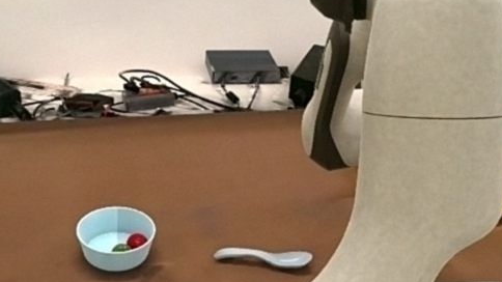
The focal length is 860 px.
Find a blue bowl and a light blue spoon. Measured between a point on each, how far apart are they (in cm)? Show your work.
Blue bowl: pixel (104, 225), depth ≈ 136.3 cm
Light blue spoon: pixel (280, 262), depth ≈ 133.0 cm
Offset in the image plane ≈ 28.2 cm
Depth offset = 136.3 − 133.0 = 3.3 cm
Straight-line distance = √(offset in the image plane² + depth offset²) = √(28.2² + 3.3²) = 28.4 cm
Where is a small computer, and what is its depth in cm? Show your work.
Position in the image: (217, 67)
Edges: (206, 66), (277, 66)
Span in pixels = 277 − 206 = 71 px
Actual span ≈ 15.5 cm
Depth = focal length × actual span / span in pixels = 860 × 15.5 / 71 = 187.7 cm
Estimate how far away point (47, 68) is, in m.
1.886
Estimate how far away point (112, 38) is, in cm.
203.3
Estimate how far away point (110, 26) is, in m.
2.093
